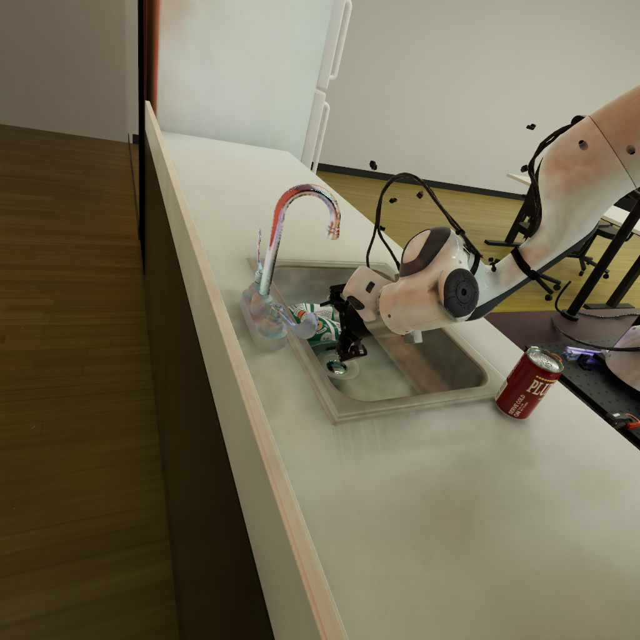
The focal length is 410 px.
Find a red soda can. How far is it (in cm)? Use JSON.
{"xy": [525, 384], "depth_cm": 59.9}
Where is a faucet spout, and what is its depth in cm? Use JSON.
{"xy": [275, 228], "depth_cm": 59.8}
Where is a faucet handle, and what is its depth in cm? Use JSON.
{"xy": [310, 319], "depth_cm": 55.5}
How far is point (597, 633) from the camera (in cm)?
39.1
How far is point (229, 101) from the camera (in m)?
1.731
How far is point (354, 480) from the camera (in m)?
0.473
